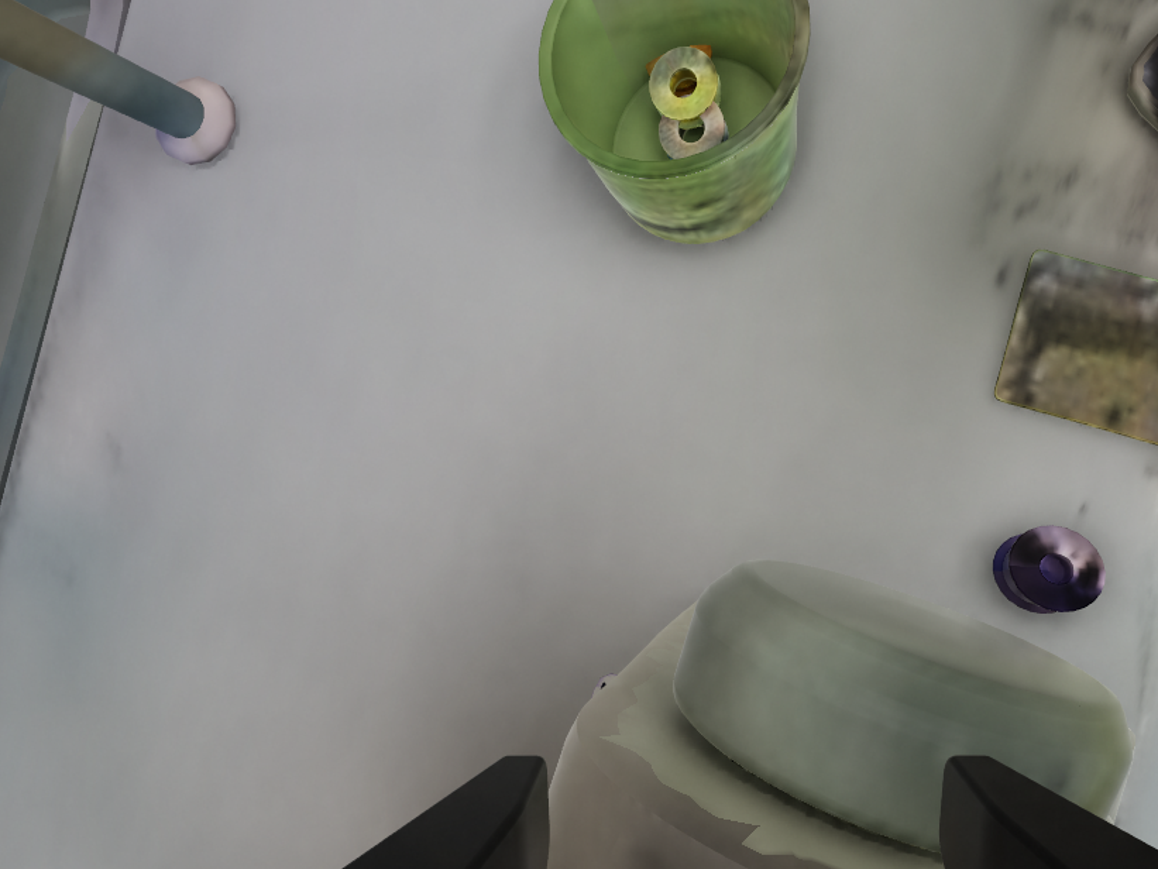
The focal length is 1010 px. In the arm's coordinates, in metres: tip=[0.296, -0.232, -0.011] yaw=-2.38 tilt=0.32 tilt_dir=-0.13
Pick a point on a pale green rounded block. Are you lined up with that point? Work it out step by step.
Pale green rounded block: at (793, 675)
Going straight down, the gripper lands at: (795, 701)
Gap right in the image ~ 0.000 m
Gap up in the image ~ 0.004 m
Image right, in the arm's axes = (cos(yaw), sin(yaw)) = (cos(-2.38), sin(-2.38)) = (-0.724, -0.690)
Image up, in the arm's axes = (-sin(yaw), cos(yaw)) = (0.690, -0.724)
Move = gap right * image right + gap up * image up = 0.000 * (-0.724, -0.690) + 0.004 * (0.690, -0.724) = (0.003, -0.003) m
Target = tip + move = (0.296, -0.232) + (0.003, -0.003) = (0.299, -0.235) m
Length of the move = sqrt(0.003**2 + (-0.003)**2) = 0.004 m
Lined up (within 0.02 m)? 0.004 < 0.02, so yes
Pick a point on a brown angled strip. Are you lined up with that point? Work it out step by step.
Brown angled strip: at (1150, 378)
Going straight down, the gripper lands at: (795, 701)
Gap right in the image ~ 0.092 m
Gap up in the image ~ 0.068 m
Image right, in the arm's axes = (cos(yaw), sin(yaw)) = (cos(-2.38), sin(-2.38)) = (-0.724, -0.690)
Image up, in the arm's axes = (-sin(yaw), cos(yaw)) = (0.690, -0.724)
Move = gap right * image right + gap up * image up = 0.092 * (-0.724, -0.690) + 0.068 * (0.690, -0.724) = (-0.020, -0.113) m
Target = tip + move = (0.296, -0.232) + (-0.020, -0.113) = (0.276, -0.345) m
Length of the move = sqrt((-0.020)**2 + (-0.113)**2) = 0.115 m
Lined up (within 0.02 m)? 0.115 >= 0.02, so no
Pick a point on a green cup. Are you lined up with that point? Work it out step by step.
Green cup: at (762, 0)
Going straight down, the gripper lands at: (795, 701)
Gap right in the image ~ -0.027 m
Gap up in the image ~ 0.180 m
Image right, in the arm's axes = (cos(yaw), sin(yaw)) = (cos(-2.38), sin(-2.38)) = (-0.724, -0.690)
Image up, in the arm's axes = (-sin(yaw), cos(yaw)) = (0.690, -0.724)
Move = gap right * image right + gap up * image up = -0.027 * (-0.724, -0.690) + 0.180 * (0.690, -0.724) = (0.144, -0.112) m
Target = tip + move = (0.296, -0.232) + (0.144, -0.112) = (0.440, -0.344) m
Length of the move = sqrt(0.144**2 + (-0.112)**2) = 0.182 m
Lined up (within 0.02 m)? 0.182 >= 0.02, so no
